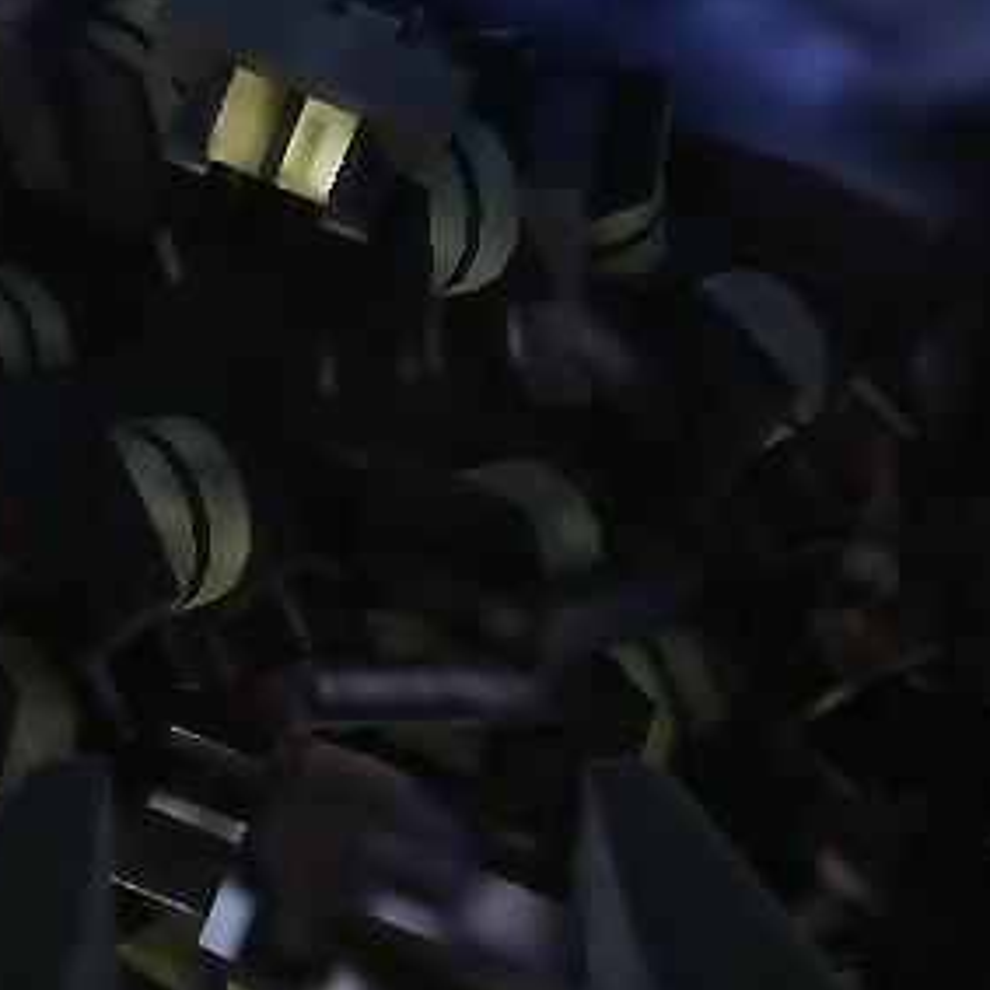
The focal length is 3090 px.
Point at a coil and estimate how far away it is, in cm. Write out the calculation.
Pixel: (344, 124)
Endpoints: (154, 25), (443, 147)
Apparent size = √((443 - 154)² + (147 - 25)²) = 314 px
True size ≈ 1.5 cm
Distance = focal length · true size / apparent size = 3090 · 1.5 / 314 = 14.8 cm
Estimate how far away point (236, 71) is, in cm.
14.9
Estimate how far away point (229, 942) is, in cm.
12.0
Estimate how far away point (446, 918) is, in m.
0.12
